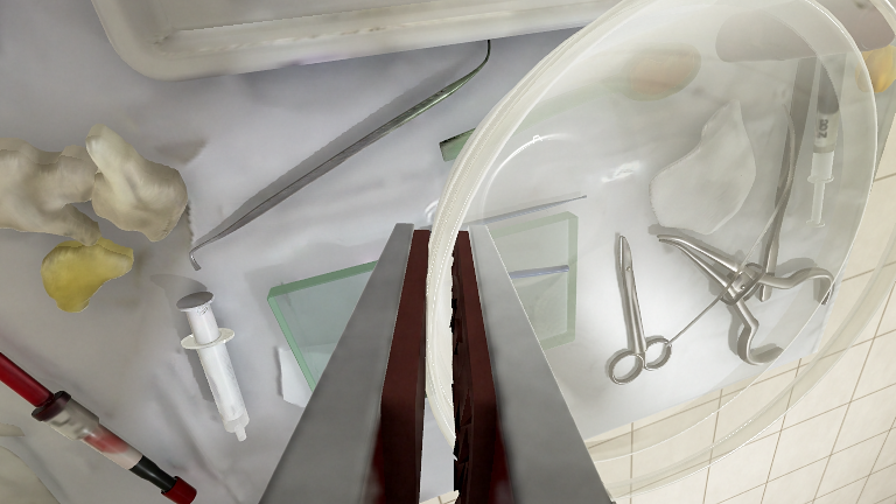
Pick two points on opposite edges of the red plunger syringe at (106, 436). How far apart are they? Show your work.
Physical span ≈ 6.3 cm
Endpoints: (47, 403), (162, 469)
Span in the image = sqrt((162 - 47)^2 + (469 - 403)^2) = 133 px
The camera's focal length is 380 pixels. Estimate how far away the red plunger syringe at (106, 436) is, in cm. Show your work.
Distance from the camera = focal length * physical span / span in the image = 380 * 6.3 / 133 = 18.0 cm
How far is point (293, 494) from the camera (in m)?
0.025
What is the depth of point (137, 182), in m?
0.137
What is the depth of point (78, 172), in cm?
13.2
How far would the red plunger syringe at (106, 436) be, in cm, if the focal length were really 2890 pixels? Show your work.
Distance from the camera = focal length * physical span / span in the image = 2890 * 6.3 / 133 = 136.9 cm
